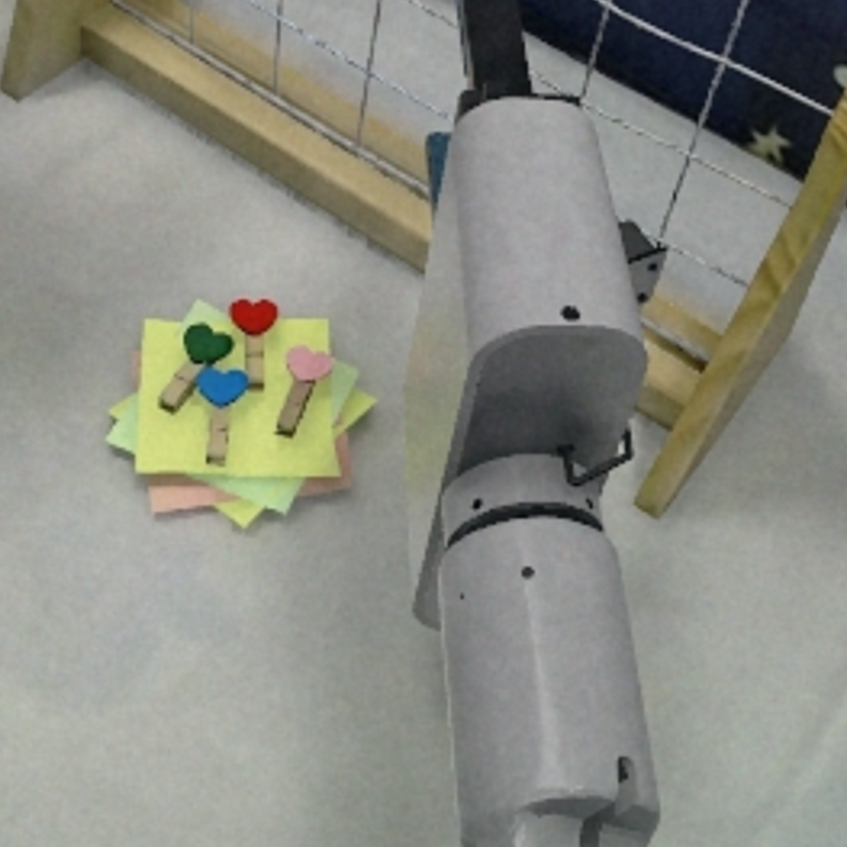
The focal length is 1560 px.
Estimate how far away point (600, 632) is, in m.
0.408
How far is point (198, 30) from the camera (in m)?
0.750
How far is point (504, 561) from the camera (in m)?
0.417
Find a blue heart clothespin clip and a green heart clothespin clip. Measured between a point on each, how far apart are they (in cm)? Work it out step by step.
Blue heart clothespin clip: at (220, 381), depth ≈ 61.8 cm
Green heart clothespin clip: at (201, 346), depth ≈ 62.7 cm
Gap in the image plane ≈ 1.6 cm
Depth gap = 62.7 - 61.8 = 0.9 cm
Total distance = √(gap in the image plane² + depth gap²) = √(1.6² + 0.9²) = 1.8 cm
